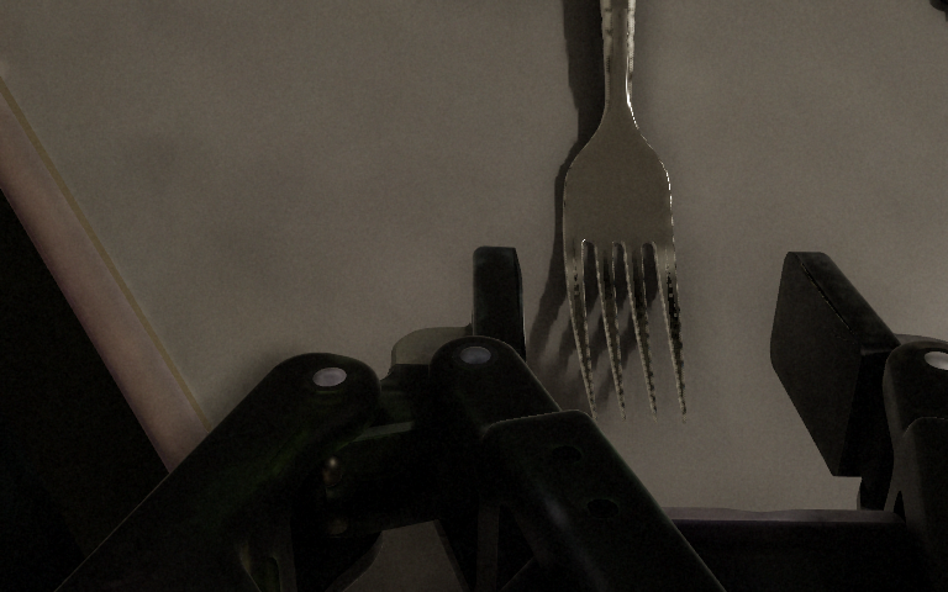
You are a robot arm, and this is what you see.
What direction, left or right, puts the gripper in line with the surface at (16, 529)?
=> Going by the photo, left.
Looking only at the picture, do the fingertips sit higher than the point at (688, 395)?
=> Yes.
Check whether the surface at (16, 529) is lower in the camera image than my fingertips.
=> Yes.
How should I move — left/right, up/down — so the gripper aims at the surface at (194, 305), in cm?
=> It needs 9.1 centimetres to the left and 1.9 centimetres down.
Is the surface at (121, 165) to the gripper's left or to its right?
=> I'd say left.
